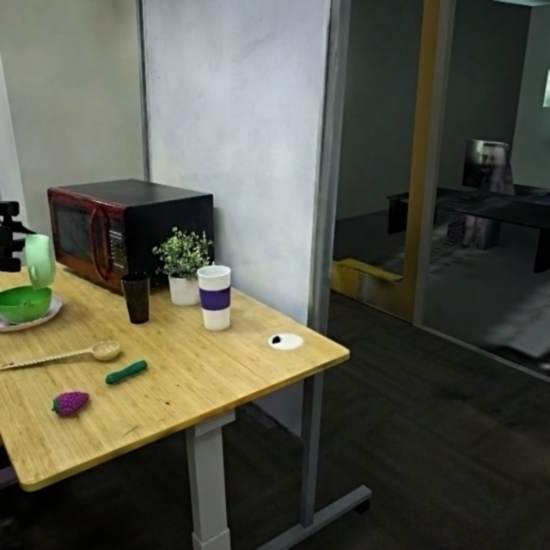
* **dist the beige spoon at 96,350 to the black cup at 140,298:** 0.20 m
* **the green plant at 180,291 compared to the beige spoon at 96,350, nearer:** The beige spoon
* **spatial distance the green plant at 180,291 to the surface at 502,491:** 1.42 m
* **depth margin the mint-green container at 39,252 over the purple grapes at 73,402:** 0.35 m
* **sensor-to-black cup at 140,298 distance:** 1.42 m
* **the teal toy vegetable at 135,370 vs the surface at 325,492 closest:** The teal toy vegetable at 135,370
* **Distance (the surface at 270,315, the white cup at 210,289):** 0.22 m
